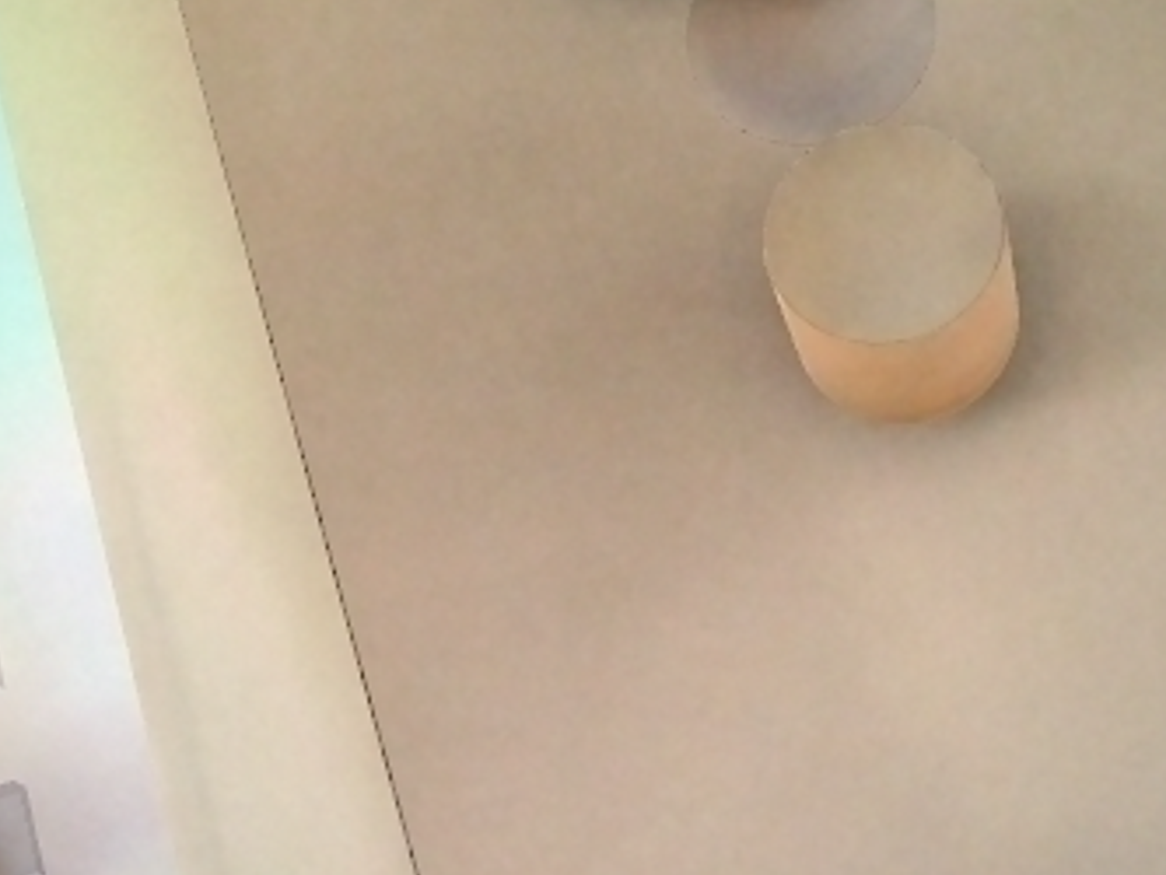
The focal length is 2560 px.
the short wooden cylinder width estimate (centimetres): 2.8
